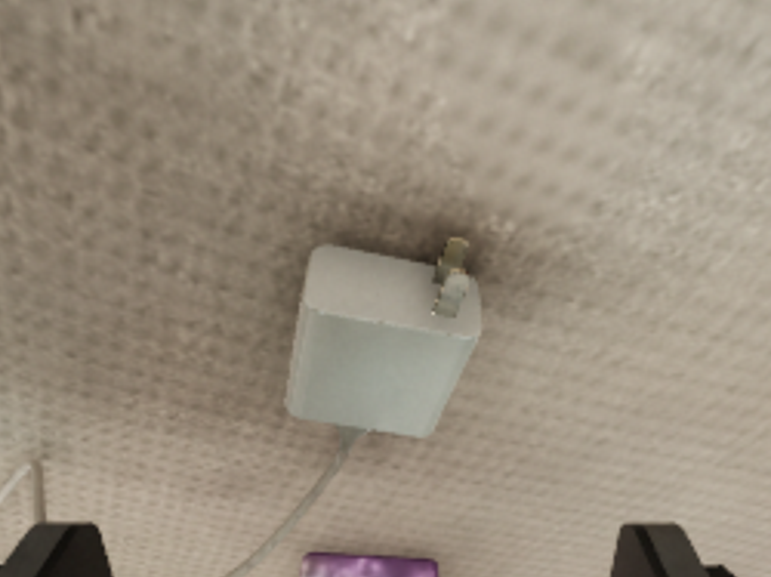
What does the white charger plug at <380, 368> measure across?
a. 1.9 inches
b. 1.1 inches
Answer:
a
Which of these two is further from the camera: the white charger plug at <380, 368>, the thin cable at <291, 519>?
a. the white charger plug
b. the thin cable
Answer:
b
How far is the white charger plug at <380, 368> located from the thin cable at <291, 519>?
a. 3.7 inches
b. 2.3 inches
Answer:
a
